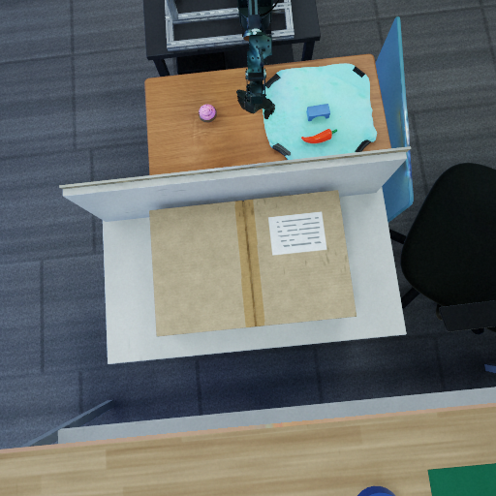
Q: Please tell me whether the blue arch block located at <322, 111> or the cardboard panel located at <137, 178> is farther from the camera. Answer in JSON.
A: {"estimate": "blue arch block"}
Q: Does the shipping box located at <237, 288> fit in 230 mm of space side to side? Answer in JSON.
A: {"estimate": false}
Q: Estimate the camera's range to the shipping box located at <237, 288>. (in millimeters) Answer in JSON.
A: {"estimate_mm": 1001}
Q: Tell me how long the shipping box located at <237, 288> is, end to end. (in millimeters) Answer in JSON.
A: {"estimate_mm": 498}
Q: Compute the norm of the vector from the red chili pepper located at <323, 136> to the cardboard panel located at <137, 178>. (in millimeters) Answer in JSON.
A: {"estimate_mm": 497}
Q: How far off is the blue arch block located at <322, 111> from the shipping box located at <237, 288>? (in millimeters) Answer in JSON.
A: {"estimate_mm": 523}
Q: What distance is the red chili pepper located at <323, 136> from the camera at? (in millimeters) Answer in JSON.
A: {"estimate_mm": 1058}
